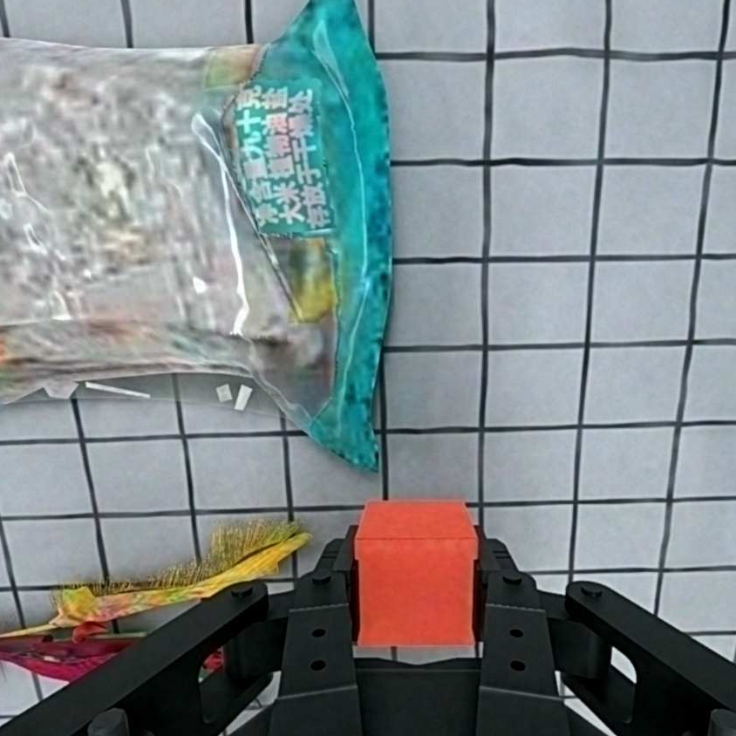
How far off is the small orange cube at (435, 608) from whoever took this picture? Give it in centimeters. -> 11.5 centimeters
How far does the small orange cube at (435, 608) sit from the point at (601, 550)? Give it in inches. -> 5.1 inches
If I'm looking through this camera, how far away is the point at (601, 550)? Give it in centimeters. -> 19.4 centimeters
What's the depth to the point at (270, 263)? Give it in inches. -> 6.7 inches
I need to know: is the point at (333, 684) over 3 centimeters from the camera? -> Yep
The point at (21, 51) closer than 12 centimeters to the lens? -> Nope
